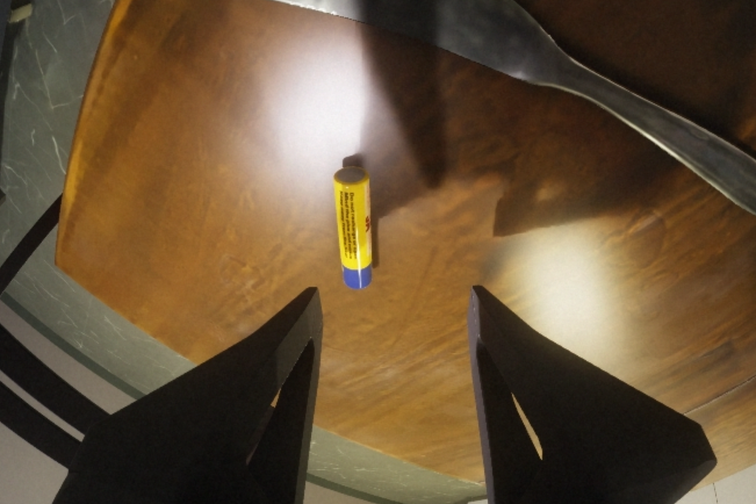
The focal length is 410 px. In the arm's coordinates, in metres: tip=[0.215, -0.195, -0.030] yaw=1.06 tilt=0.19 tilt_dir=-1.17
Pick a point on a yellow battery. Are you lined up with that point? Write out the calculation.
Yellow battery: pixel (350, 217)
Spot straight below the gripper: (404, 241)
Offset right in the picture ≈ -0.014 m
Offset up in the picture ≈ 0.017 m
Picture right, in the arm's axes = (cos(yaw), sin(yaw)) = (cos(1.06), sin(1.06)) = (0.489, 0.872)
Picture up, in the arm's axes = (-sin(yaw), cos(yaw)) = (-0.872, 0.489)
Move = offset right * picture right + offset up * picture up = -0.014 * (0.489, 0.872) + 0.017 * (-0.872, 0.489) = (-0.022, -0.004) m
Target = tip + move = (0.215, -0.195) + (-0.022, -0.004) = (0.193, -0.199) m
Distance to move = sqrt((-0.022)^2 + (-0.004)^2) = 0.022 m
Lined up (within 0.02 m)? 0.022 >= 0.02, so no
